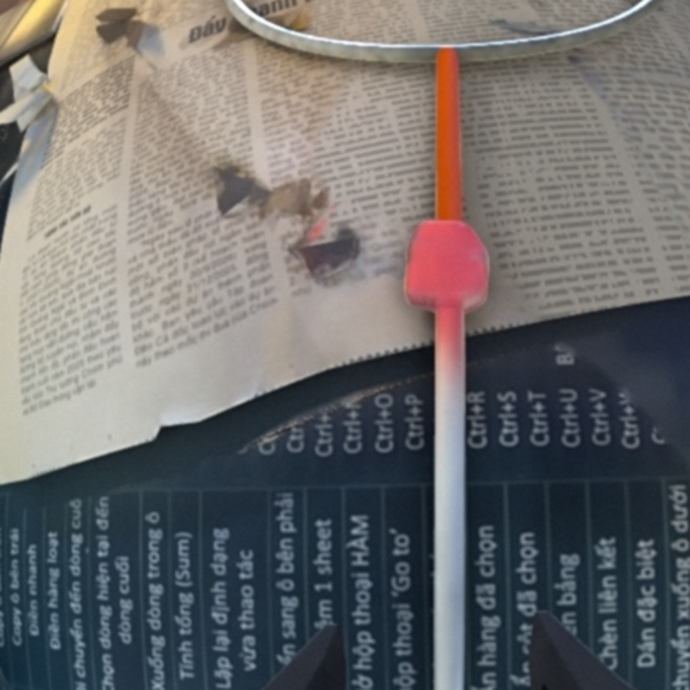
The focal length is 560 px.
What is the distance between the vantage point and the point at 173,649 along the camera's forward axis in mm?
158

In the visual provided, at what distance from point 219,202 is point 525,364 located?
0.115m

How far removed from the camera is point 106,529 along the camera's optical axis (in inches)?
7.02

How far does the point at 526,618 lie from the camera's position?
0.450 ft

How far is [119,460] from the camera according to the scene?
186mm

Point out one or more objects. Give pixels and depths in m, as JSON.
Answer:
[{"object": "flat rectangular plate", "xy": [43, 12], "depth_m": 0.349}]

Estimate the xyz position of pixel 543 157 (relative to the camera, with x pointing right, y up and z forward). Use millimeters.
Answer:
(63, 65, 172)

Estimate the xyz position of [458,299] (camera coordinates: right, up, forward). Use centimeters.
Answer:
(3.0, 1.3, 14.9)

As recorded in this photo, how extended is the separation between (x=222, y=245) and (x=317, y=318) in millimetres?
44

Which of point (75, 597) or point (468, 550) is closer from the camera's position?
point (468, 550)

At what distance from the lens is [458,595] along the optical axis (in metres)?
0.125

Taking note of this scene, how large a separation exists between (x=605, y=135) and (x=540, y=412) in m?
0.103

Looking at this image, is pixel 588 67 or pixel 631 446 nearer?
pixel 631 446

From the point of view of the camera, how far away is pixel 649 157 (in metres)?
0.169

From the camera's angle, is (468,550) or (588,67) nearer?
(468,550)

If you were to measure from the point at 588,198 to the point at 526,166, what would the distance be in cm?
2.3

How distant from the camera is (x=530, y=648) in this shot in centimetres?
9.4

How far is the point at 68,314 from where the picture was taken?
0.627 ft
